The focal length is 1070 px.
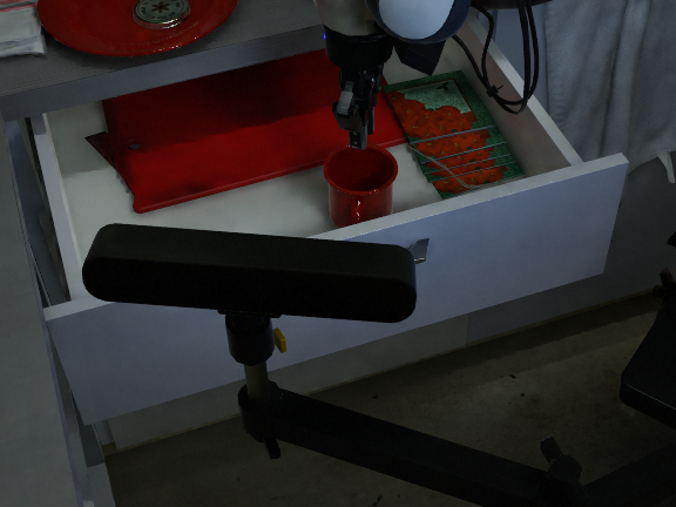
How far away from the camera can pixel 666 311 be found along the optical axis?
3.810ft

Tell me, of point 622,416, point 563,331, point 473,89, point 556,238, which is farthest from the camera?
point 563,331

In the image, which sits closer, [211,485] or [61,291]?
[61,291]

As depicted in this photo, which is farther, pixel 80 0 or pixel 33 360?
pixel 80 0

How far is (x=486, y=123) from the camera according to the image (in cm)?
145.3

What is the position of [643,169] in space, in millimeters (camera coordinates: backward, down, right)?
(-1824, -144, 525)

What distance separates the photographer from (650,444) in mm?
1990

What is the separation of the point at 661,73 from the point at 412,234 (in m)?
0.70

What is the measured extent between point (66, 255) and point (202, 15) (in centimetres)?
37.0

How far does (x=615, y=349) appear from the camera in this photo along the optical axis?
84.30 inches

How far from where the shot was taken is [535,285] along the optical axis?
4.363ft

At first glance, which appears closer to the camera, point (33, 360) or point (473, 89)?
point (33, 360)

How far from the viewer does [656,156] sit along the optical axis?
179.9cm

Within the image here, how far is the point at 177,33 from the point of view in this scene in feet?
4.39

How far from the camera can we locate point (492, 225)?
3.994 feet

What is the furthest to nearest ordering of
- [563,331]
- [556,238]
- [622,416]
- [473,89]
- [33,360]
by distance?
[563,331] > [622,416] > [473,89] > [556,238] > [33,360]

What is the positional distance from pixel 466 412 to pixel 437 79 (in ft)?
2.54

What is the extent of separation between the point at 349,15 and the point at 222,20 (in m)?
0.27

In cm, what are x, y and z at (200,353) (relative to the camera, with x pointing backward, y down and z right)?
(-120.8, 11.4, -15.6)

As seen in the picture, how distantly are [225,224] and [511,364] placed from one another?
3.083 feet

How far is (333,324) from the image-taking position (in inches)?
49.23

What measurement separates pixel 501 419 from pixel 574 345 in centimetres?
23.9

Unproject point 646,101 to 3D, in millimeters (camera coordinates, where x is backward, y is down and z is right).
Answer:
(-1696, -242, 491)
